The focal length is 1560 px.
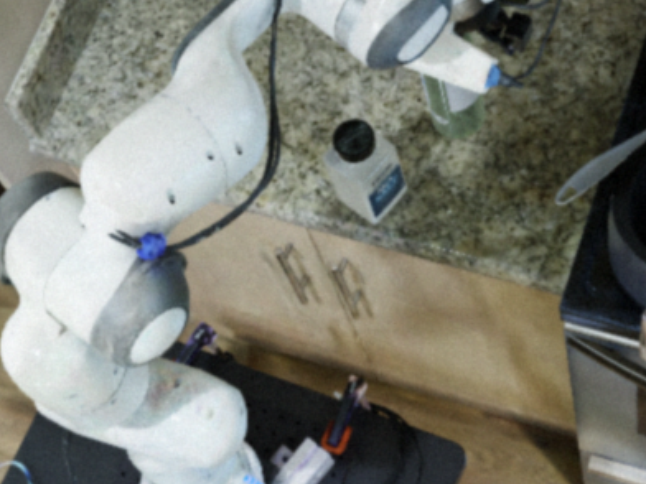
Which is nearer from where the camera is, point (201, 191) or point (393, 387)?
point (201, 191)

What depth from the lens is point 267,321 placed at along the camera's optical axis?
9.224 ft

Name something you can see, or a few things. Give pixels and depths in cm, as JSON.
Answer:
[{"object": "sea salt container", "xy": [378, 172], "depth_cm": 203.1}]

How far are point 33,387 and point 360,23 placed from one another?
18.81 inches

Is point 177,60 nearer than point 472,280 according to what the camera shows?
Yes

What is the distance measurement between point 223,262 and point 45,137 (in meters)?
0.423

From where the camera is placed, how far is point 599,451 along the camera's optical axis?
8.248 ft

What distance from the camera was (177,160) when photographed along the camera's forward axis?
1.411m

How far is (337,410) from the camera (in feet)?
7.061

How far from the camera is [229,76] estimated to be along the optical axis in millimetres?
1466

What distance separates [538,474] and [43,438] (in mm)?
1054

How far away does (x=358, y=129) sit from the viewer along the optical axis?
200.8cm

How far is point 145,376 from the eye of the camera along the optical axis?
163.2 centimetres

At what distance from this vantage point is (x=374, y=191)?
206.0 cm

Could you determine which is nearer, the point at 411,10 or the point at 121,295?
the point at 121,295

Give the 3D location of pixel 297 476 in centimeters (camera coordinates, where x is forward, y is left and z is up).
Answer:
(206.8, 3.4, -31.2)

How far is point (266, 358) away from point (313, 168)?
96.4cm

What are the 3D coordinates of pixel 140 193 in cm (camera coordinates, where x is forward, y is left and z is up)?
(139.9, 16.2, 4.3)
